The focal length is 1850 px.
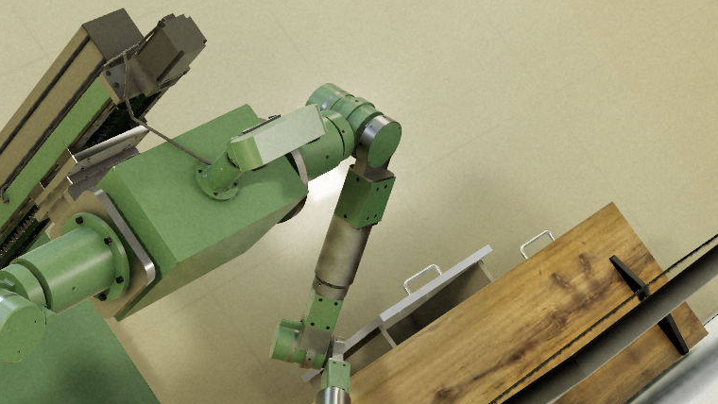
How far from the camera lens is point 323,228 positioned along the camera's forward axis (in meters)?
4.08

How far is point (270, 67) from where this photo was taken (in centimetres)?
422.6

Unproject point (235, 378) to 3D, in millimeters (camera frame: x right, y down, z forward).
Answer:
(-251, 361, 3777)

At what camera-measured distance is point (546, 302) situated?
369.7 centimetres

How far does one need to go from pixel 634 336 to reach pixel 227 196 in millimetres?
760

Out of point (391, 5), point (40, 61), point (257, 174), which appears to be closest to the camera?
point (257, 174)

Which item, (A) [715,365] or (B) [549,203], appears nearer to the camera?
(A) [715,365]

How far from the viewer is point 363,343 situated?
3.56 metres

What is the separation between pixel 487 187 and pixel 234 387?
0.95m

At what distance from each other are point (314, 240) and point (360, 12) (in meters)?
0.68

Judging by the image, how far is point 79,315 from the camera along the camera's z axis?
3.36 metres

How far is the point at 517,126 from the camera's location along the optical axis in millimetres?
4563

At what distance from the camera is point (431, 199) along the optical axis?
14.093 ft

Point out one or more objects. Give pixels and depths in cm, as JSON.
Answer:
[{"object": "black television", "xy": [596, 342], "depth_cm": 285.5}]

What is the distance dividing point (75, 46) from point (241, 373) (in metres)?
1.28

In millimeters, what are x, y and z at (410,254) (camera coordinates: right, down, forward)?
(116, 118, 4183)

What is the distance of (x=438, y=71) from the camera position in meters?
4.51

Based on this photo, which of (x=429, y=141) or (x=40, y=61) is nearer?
(x=40, y=61)
